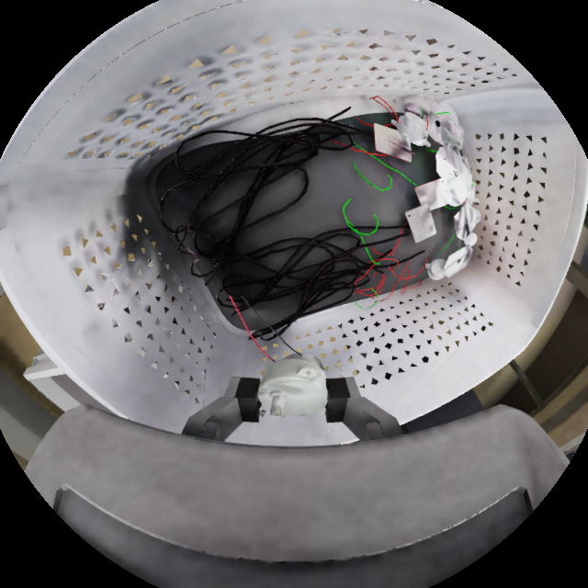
- Checking: how far is the small white round motor located at 298,381 from the spot at pixel 334,46? Reply in plain English.
- About 206 mm apart.
- Give the depth of the white plastic basket located at 41,290 relative to the camera. Reply in plain English.
- 84 mm or so.
- How far from the camera would you say the small white round motor located at 298,381 is? Reply in plain English.
- Its depth is about 94 mm.
- What's the depth of the spot at pixel 485,183 in this frame? Reply in plain English.
- The depth is 213 mm.
- What's the depth to the spot at pixel 387,281? Reply in plain English.
- The spot at pixel 387,281 sits about 326 mm away.
- Who is nearer to the camera, the spot at pixel 272,518 or the spot at pixel 273,208? Reply in plain English.
- That would be the spot at pixel 272,518.
- depth from camera for the spot at pixel 334,46
Reply in plain English.
- Looks like 80 mm.
- How far is the spot at pixel 431,409 from me, looking through this camera? Reply in plain English.
- The depth is 212 mm.
